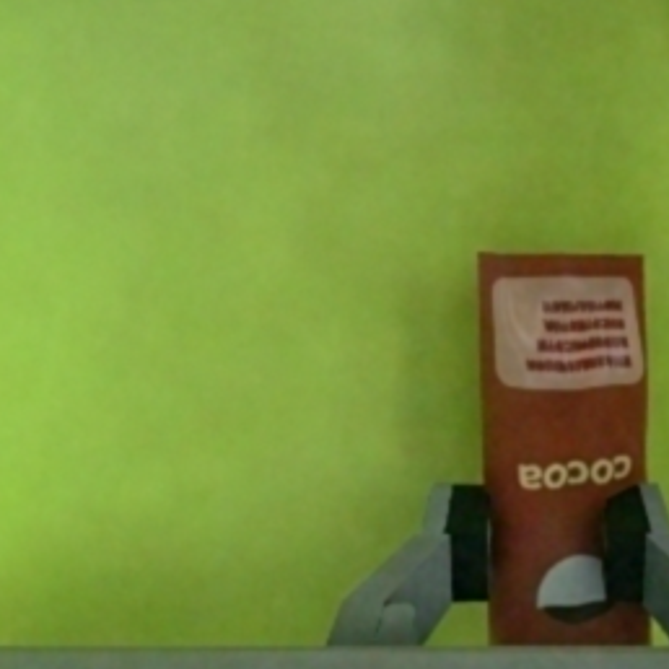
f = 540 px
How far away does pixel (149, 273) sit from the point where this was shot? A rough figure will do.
Looks like 6 inches.

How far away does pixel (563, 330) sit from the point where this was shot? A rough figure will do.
Looks like 5 inches.

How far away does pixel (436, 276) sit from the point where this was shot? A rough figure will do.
Looks like 6 inches.

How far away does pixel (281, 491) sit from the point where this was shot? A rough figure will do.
Looks like 7 inches.

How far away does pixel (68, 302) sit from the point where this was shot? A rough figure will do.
Looks like 6 inches.

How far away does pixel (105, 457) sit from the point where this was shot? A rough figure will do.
Looks like 7 inches.

